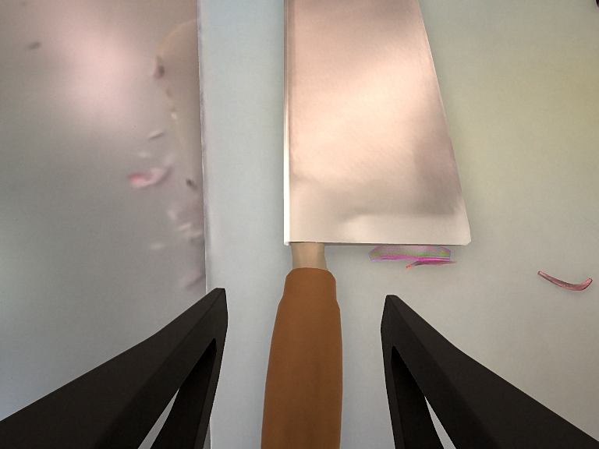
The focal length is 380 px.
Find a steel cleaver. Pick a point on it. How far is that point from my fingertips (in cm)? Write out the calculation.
Where the fingertips would meet: pixel (304, 307), depth ≈ 11.5 cm
Steel cleaver: pixel (355, 81), depth ≈ 20.9 cm
Ahead = object depth - fingertip depth = 20.9 - 11.5 = 9.4 cm
Right of the fingertips ≈ 2.9 cm
Down from the fingertips ≈ -10.4 cm
Straight-line distance = √(ahead² + right² + down²) = √(9.4² + 2.9² + (-10.4)²) = 14.3 cm
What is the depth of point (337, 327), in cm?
14.6
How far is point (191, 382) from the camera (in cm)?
9.8
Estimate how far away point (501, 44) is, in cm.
23.2
